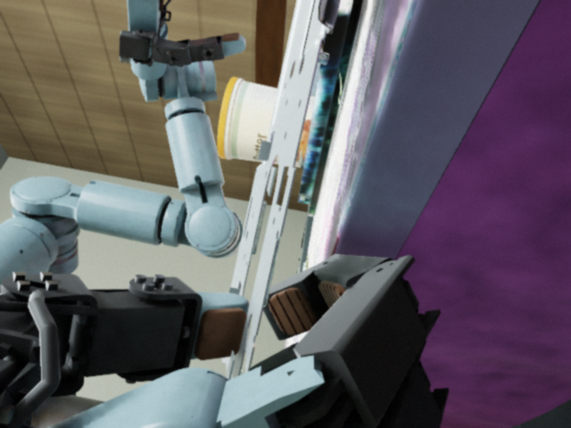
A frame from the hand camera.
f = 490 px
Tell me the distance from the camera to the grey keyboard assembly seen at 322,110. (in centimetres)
42.4 centimeters

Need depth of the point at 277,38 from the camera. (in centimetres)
118.1 centimeters

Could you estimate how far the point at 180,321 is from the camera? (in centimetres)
16.9 centimeters

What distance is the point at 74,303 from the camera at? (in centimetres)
15.6 centimeters

